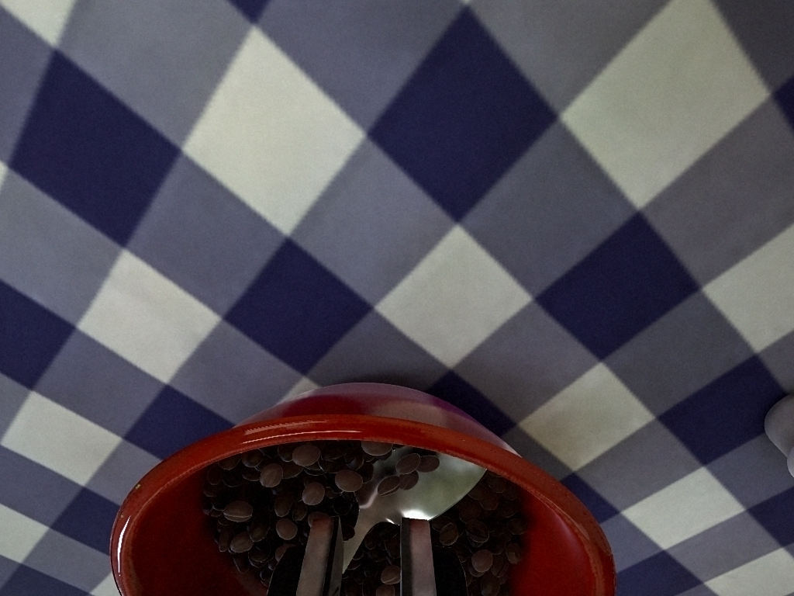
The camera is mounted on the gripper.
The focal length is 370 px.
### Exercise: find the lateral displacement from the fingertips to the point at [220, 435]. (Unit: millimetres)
38 left

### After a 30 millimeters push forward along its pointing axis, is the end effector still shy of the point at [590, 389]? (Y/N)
Y.

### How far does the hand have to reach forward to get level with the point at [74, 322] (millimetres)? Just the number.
68

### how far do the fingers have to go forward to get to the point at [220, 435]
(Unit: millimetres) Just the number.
10

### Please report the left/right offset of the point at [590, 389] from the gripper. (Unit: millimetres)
86 right

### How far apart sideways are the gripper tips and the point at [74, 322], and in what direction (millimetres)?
120 left

